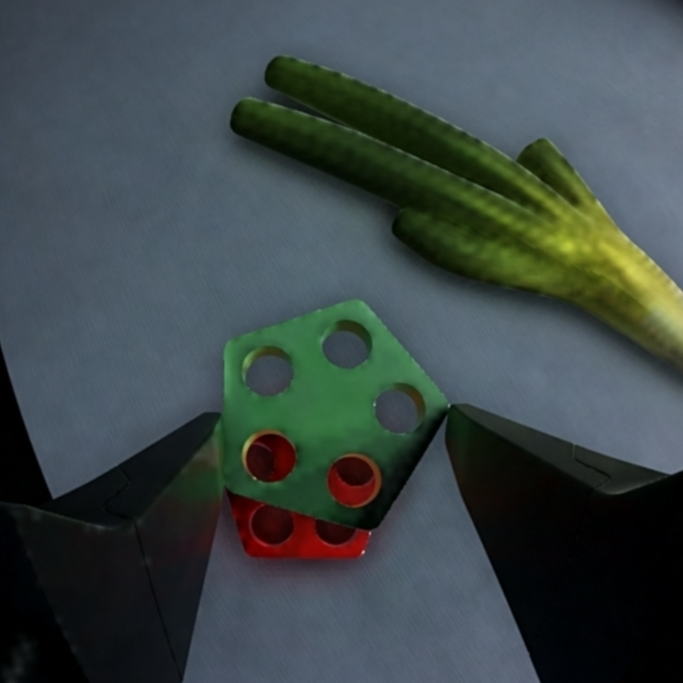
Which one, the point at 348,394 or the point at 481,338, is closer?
the point at 348,394

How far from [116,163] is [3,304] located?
7.2cm

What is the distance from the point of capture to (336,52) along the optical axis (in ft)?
0.667

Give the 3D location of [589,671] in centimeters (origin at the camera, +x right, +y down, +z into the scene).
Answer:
(3.8, 5.0, 5.6)

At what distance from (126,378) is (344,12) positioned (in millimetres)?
208

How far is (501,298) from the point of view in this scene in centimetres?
16.9

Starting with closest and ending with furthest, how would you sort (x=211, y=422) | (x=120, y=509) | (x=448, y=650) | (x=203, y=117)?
(x=120, y=509)
(x=211, y=422)
(x=448, y=650)
(x=203, y=117)

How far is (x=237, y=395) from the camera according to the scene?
107mm

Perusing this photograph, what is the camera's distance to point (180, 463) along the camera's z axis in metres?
0.073

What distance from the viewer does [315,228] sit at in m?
0.171

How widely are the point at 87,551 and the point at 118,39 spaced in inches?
9.88

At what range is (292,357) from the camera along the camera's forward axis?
0.363ft

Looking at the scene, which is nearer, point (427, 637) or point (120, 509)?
point (120, 509)

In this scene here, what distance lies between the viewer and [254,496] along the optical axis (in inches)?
3.95

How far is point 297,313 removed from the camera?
0.161 metres

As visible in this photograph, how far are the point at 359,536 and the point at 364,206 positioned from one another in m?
0.114

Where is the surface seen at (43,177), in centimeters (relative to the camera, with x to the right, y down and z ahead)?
(-12.3, -6.8, 16.9)
